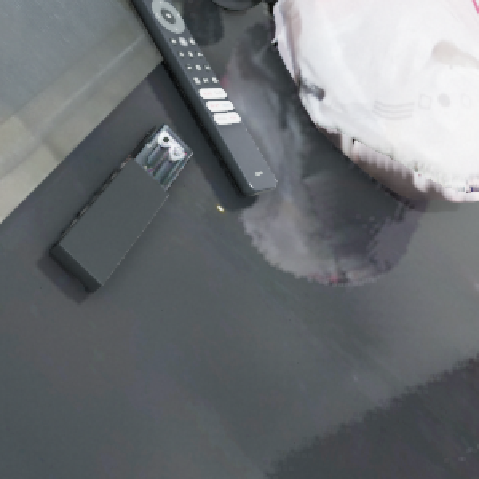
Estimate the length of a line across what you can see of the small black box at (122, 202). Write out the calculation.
True size: about 3.5 cm
Edges: (103, 186), (148, 224)
Size in the image = sqrt((148 - 103)^2 + (224 - 186)^2) = 59 px
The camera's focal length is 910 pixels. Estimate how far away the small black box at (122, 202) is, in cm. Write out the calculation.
Distance from the camera = focal length * true size / size in the image = 910 * 3.5 / 59 = 54.0 cm
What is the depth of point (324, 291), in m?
0.66
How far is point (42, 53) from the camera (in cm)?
59.2
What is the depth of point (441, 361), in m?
0.71
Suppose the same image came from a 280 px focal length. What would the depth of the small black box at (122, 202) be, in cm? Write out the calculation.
Distance from the camera = focal length * true size / size in the image = 280 * 3.5 / 59 = 16.6 cm
